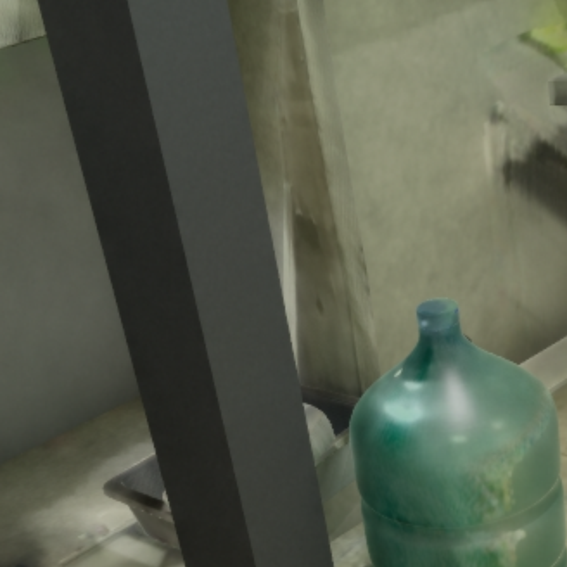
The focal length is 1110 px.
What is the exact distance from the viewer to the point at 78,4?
1183mm

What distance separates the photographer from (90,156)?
1.265 m

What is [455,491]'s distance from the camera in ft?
4.360

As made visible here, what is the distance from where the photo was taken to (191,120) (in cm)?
121.4

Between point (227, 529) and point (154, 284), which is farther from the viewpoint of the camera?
point (227, 529)

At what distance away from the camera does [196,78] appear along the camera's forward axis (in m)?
1.215

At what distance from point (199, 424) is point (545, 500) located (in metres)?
0.453

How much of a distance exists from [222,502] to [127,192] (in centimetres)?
39.7

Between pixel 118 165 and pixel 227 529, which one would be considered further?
pixel 227 529

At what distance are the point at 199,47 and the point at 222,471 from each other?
0.490m

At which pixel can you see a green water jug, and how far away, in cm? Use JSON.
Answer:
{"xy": [500, 517], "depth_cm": 134.7}

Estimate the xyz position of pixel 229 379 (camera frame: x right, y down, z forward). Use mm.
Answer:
(-64, 113, 1296)

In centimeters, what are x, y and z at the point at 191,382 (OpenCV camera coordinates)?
(-10.9, 11.8, 130.6)

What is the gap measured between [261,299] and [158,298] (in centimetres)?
12.6

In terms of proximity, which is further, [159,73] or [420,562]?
[420,562]

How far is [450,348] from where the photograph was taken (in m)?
1.382

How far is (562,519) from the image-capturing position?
1.433 meters

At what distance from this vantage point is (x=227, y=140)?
125.9cm
